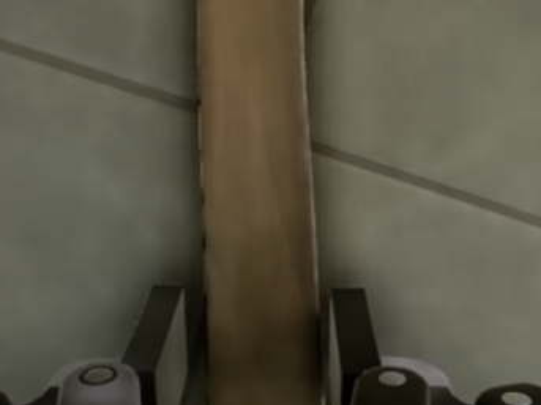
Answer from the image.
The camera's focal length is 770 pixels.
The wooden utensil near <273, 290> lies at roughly 157 mm from the camera.
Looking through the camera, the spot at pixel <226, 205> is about 151 mm away.
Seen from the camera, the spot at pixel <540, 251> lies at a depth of 164 mm.
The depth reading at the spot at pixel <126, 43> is 154 mm.
